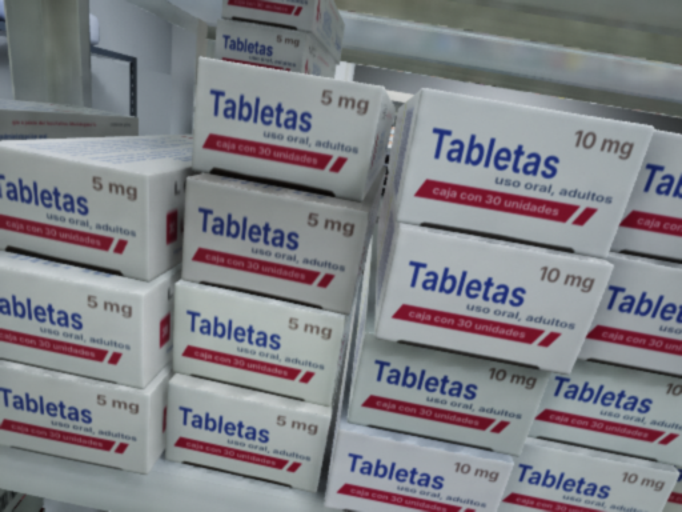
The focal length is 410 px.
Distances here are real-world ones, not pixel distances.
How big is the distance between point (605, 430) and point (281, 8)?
199 mm

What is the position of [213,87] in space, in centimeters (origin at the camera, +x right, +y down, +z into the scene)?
(-2.9, -3.8, 9.4)

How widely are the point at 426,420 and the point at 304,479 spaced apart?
3.8 centimetres

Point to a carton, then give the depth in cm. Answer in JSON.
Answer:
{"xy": [323, 114], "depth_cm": 9.2}

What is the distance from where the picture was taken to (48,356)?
100 millimetres

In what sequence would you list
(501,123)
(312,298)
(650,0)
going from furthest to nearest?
(650,0), (312,298), (501,123)

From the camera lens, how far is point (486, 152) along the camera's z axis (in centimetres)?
7.8

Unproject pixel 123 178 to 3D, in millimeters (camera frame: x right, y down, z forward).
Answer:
(-48, -17, 91)

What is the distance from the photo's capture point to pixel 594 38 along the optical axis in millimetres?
335

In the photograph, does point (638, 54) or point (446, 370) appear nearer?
point (446, 370)

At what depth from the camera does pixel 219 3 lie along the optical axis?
19.82 inches

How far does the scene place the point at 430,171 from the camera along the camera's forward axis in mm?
80

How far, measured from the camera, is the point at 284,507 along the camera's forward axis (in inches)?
4.51

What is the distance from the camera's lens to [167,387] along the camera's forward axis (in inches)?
4.31

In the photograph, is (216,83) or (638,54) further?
(638,54)

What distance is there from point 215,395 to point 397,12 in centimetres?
34.5

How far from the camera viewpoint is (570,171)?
0.077 m

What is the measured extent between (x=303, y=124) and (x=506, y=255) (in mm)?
52
